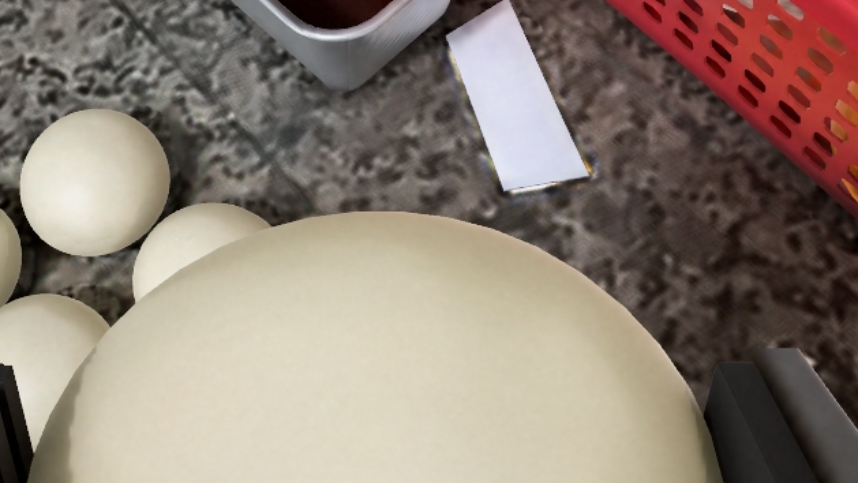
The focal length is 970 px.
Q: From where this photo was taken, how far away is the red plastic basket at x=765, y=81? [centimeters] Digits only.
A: 31.9
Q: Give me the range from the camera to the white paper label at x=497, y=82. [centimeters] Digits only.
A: 36.5
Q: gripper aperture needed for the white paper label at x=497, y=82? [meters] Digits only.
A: 0.030
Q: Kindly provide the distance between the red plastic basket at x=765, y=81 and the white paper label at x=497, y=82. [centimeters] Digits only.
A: 9.4
